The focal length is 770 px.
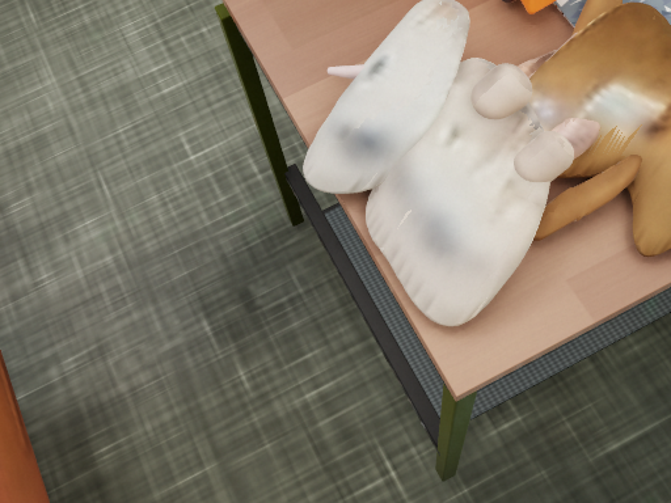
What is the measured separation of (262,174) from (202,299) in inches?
8.70

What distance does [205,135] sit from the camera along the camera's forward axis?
1.25 m

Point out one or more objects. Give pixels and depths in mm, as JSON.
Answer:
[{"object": "white plush toy", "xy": [426, 173], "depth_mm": 592}]

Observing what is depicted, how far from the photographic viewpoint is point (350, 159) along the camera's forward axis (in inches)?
24.08

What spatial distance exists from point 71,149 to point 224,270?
35.3 centimetres

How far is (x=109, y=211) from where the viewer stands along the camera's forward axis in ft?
3.98

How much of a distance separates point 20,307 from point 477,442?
27.45 inches

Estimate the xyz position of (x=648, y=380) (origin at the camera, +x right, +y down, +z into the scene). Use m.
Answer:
(0.414, 0.171, 1.023)

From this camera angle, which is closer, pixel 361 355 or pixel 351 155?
pixel 351 155

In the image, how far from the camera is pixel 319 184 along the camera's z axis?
2.044ft

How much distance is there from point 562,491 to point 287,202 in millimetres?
531

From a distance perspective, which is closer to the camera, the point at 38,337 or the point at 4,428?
the point at 4,428

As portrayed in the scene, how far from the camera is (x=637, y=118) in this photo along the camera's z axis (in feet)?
1.97

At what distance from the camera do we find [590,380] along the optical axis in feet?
3.38

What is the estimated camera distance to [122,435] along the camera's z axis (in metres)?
1.07

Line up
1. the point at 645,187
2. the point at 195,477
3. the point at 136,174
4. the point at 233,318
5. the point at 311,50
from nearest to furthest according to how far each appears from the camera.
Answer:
the point at 645,187
the point at 311,50
the point at 195,477
the point at 233,318
the point at 136,174

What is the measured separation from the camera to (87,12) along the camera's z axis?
4.560 ft

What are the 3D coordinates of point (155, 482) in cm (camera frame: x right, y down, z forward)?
(-24.1, 31.0, 103.5)
